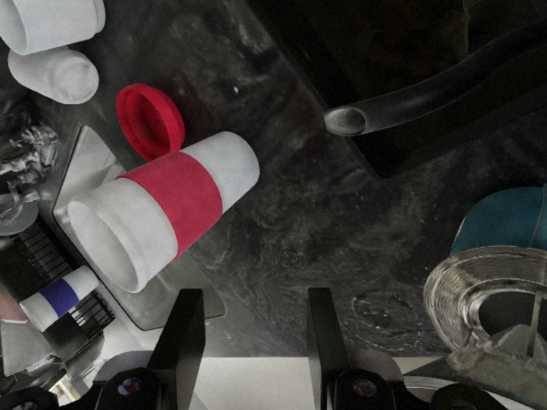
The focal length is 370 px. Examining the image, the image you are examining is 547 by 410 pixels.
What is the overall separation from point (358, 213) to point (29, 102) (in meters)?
0.644

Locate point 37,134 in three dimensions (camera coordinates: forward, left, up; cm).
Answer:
(63.7, 41.8, 12.5)

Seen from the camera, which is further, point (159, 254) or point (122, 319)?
point (122, 319)

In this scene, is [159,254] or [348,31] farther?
[348,31]

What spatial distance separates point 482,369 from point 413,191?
172 millimetres

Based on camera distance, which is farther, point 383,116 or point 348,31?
point 348,31

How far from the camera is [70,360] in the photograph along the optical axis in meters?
1.149

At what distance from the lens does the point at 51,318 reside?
0.890m

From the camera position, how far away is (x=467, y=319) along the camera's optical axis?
8.01 inches

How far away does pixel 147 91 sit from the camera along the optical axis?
0.382 meters

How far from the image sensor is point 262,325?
550 millimetres

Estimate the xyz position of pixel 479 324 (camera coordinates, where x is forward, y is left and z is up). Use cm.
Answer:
(20.4, -11.1, -6.4)

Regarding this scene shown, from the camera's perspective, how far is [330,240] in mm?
370

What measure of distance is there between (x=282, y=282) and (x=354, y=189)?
189 millimetres

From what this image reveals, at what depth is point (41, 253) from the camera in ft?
3.844

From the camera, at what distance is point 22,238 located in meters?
1.234

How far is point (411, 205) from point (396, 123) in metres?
0.192
